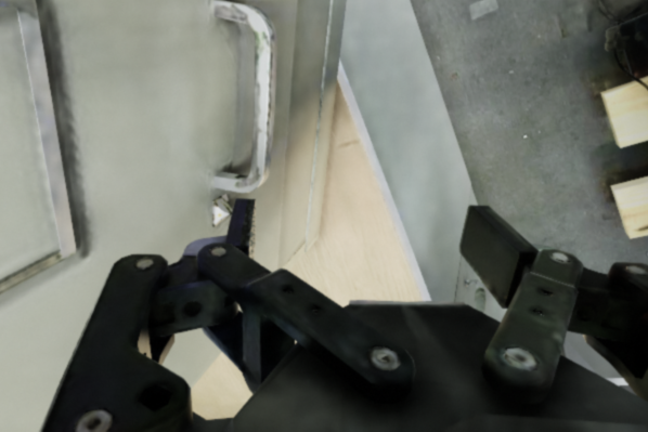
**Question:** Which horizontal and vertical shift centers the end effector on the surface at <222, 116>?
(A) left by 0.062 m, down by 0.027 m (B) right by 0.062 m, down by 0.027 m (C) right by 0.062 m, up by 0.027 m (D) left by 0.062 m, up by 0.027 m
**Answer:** D

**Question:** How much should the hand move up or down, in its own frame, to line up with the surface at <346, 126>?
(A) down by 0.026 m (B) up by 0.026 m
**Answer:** A

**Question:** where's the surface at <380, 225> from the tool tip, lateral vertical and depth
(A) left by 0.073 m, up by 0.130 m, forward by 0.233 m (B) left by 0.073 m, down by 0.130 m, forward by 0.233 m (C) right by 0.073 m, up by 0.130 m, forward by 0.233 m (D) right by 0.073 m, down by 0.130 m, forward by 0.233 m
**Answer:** D

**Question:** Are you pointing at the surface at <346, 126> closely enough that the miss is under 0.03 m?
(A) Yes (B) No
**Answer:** B

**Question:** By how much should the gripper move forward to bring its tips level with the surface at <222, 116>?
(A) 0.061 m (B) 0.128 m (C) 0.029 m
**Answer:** A

